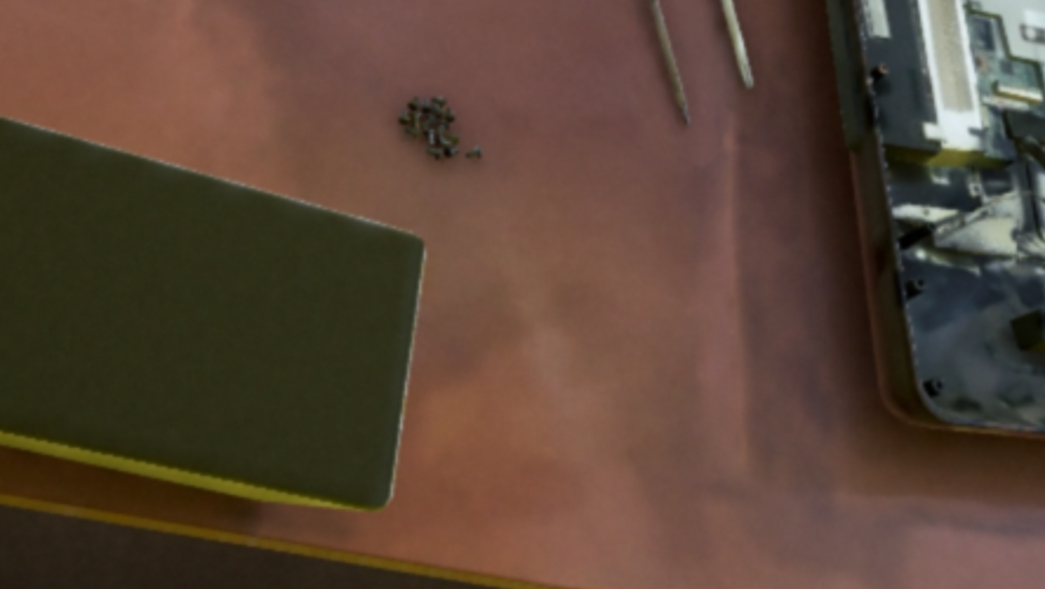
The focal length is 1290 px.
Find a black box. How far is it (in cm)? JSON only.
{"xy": [3, 286], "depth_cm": 25.4}
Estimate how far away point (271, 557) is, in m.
0.88
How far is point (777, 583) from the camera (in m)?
0.47
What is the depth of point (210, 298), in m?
0.27
